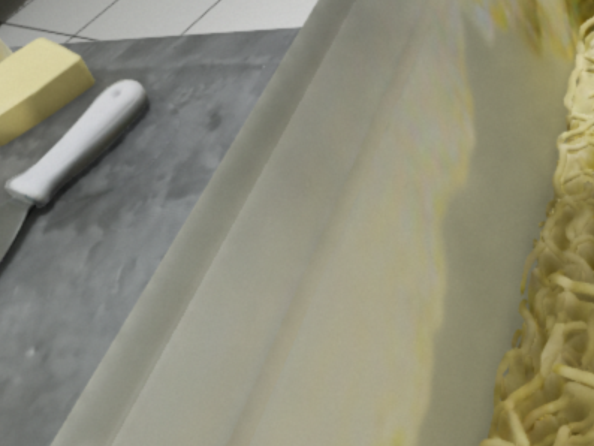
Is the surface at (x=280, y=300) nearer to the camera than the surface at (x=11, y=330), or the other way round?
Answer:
the surface at (x=280, y=300)
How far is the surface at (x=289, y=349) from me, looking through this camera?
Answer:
~170mm
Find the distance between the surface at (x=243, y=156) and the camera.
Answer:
~177mm
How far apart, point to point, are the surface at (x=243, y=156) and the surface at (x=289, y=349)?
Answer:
~43mm
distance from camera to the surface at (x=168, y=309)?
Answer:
~152mm
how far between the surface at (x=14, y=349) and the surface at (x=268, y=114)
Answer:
~302mm
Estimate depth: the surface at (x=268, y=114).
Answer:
~185mm
